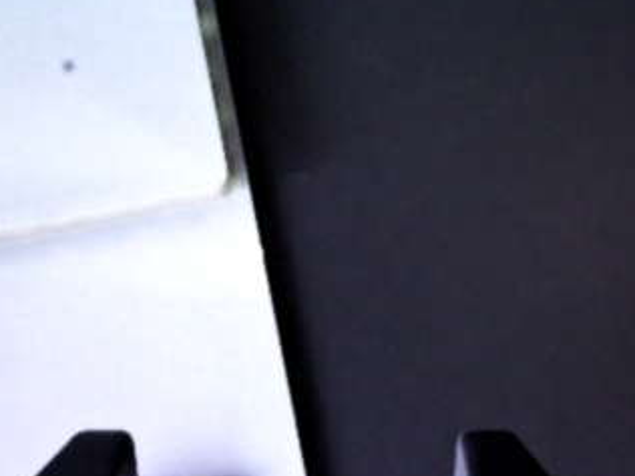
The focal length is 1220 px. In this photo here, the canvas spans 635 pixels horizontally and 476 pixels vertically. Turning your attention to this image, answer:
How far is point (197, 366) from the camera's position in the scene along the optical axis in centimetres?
21.0

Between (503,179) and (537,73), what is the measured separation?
2.0 centimetres

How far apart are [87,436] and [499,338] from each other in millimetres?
136

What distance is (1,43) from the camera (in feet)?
0.655

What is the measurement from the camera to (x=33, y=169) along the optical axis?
0.198 m

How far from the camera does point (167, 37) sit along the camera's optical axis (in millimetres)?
200

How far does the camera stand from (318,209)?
218 millimetres

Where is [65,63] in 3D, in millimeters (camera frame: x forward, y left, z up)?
(199, 41, 29)

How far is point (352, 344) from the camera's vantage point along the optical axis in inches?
8.53

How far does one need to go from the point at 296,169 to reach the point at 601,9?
6.3cm

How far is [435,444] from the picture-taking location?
21.6 centimetres

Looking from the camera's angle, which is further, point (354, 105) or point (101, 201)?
point (354, 105)

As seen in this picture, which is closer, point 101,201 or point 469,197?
point 101,201

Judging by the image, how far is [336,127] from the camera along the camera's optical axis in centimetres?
21.9

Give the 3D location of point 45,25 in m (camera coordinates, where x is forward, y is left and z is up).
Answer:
(0.200, 0.044, 0.035)

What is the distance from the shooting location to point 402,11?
0.220m

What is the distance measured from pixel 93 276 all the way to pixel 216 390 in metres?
0.029

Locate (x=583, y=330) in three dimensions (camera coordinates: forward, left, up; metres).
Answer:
(0.217, -0.048, -0.017)

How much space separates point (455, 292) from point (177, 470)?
5.8cm
